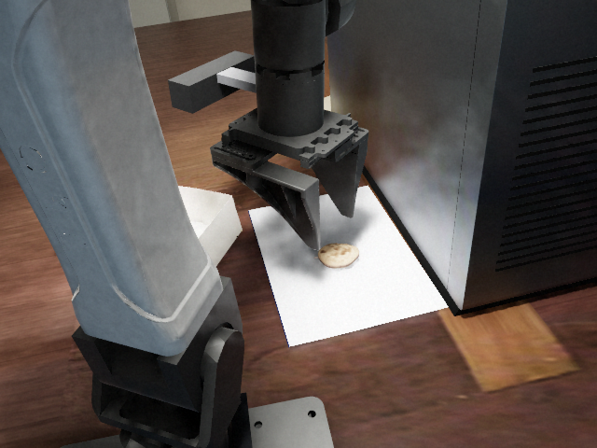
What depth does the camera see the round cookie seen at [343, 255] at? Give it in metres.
0.528m

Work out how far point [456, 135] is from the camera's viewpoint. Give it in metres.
0.398m

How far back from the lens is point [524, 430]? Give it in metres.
0.379m

